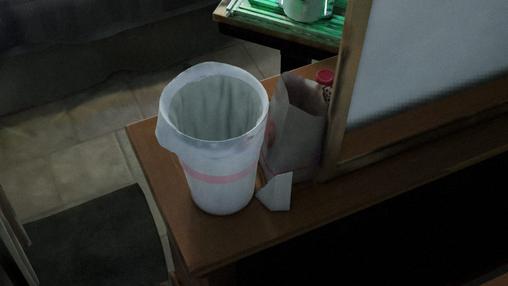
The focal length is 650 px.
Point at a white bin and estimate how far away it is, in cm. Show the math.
Position in the image: (225, 105)
Endpoints: (155, 128), (260, 146)
Apparent size = sqrt((260 - 155)**2 + (146 - 128)**2) = 107 px
Actual size ~ 23.3 cm
Distance = focal length * actual size / apparent size = 650 * 23.3 / 107 = 141.5 cm
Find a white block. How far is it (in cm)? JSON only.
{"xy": [276, 198], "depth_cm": 159.4}
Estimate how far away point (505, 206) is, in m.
2.11
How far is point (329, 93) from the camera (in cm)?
150.3
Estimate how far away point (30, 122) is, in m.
3.00
